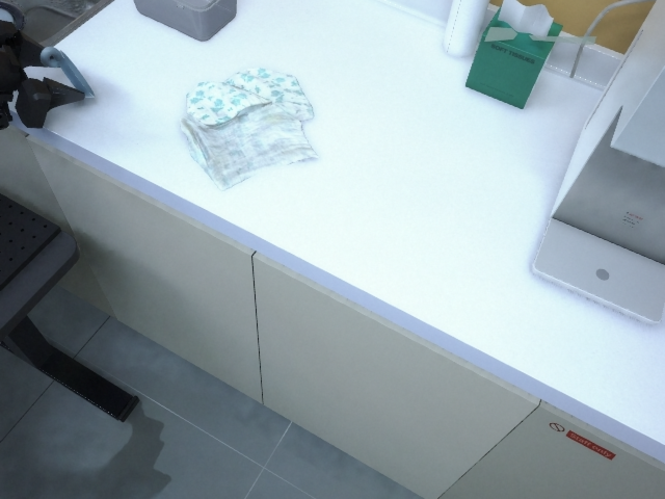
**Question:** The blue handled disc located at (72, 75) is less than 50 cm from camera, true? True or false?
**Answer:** false

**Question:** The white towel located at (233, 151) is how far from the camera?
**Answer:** It's roughly 93.2 cm from the lens.

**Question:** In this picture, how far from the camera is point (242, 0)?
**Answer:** Somewhere near 115.2 cm.

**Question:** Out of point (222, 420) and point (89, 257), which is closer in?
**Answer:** point (89, 257)

